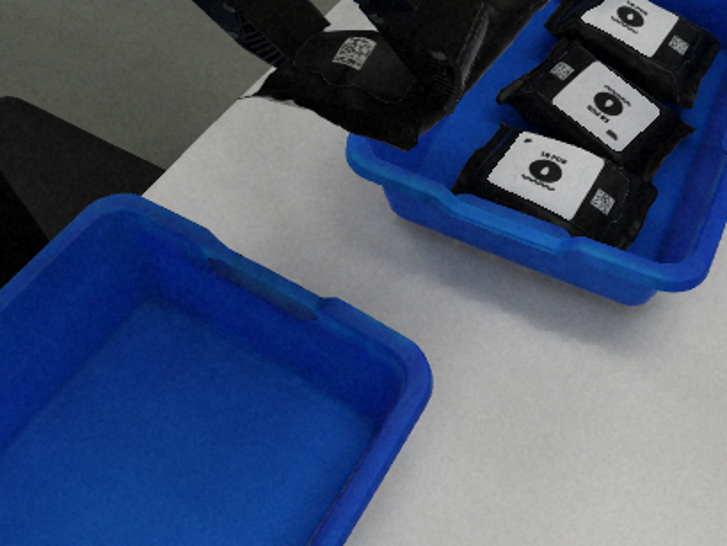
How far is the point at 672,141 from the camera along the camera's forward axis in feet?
1.871

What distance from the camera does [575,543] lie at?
44.2 centimetres

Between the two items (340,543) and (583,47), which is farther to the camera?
(583,47)

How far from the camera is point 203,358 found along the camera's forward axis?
0.516 metres

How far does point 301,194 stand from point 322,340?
0.156 meters

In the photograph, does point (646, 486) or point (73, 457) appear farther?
point (73, 457)

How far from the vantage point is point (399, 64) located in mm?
307

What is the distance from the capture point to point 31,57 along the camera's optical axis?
5.843ft

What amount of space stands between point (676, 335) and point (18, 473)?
41.7cm

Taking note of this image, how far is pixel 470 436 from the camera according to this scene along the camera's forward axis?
1.571 feet

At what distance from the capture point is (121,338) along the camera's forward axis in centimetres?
52.7

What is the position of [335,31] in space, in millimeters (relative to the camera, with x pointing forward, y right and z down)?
(323, -11, -98)

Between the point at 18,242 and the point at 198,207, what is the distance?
0.572m

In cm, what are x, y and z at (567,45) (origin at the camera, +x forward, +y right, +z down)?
(60.8, 16.0, -17.8)

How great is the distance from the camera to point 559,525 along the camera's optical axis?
448 millimetres

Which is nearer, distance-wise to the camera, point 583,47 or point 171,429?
point 171,429

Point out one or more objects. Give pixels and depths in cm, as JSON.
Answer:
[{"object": "black package", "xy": [338, 84], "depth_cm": 30.3}]

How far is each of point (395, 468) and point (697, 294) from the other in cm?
23.7
